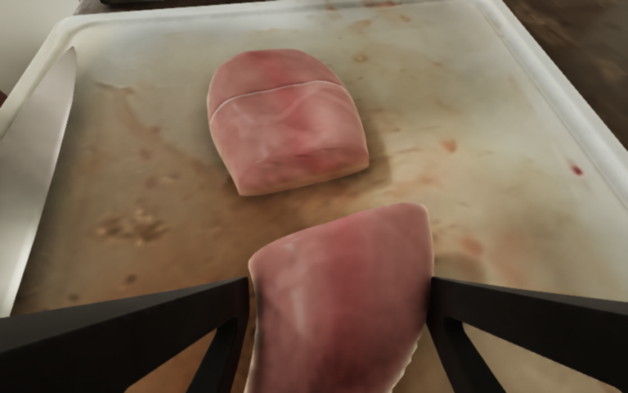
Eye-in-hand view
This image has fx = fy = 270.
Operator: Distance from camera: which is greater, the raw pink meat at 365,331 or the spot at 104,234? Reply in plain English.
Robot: Of the two, the raw pink meat at 365,331 and the spot at 104,234, the farther is the spot at 104,234.
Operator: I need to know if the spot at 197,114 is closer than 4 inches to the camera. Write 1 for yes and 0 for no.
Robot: 0
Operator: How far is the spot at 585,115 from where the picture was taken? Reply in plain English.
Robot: The camera sees the spot at 585,115 at a depth of 17.5 centimeters.
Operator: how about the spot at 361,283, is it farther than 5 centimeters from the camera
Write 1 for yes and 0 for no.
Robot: 1
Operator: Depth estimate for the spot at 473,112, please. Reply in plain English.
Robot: The camera sees the spot at 473,112 at a depth of 17.9 centimeters.
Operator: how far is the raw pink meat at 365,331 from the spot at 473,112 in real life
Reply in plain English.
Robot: distance from the spot at 473,112 to the raw pink meat at 365,331 is roughly 16.8 centimeters
